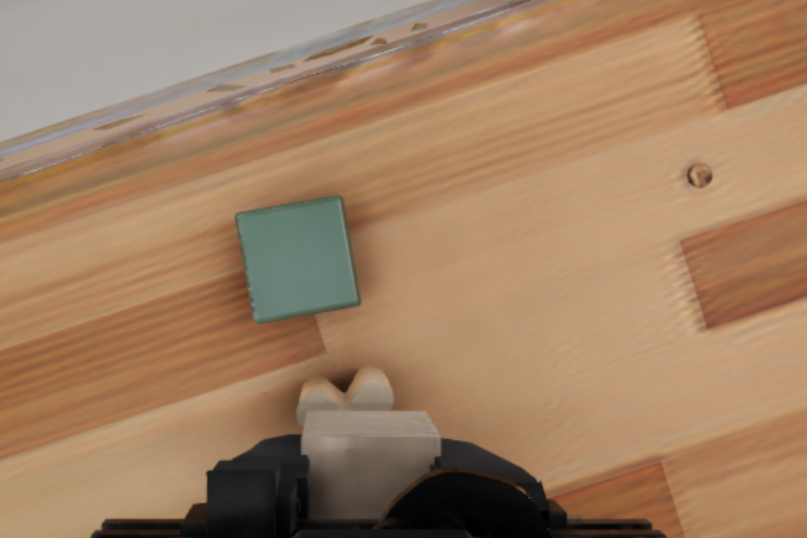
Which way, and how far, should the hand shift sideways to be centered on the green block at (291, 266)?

Should be 19mm left.

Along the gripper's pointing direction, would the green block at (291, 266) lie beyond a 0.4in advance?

yes

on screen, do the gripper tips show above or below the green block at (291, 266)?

The gripper tips appear below the green block at (291, 266) in the picture.

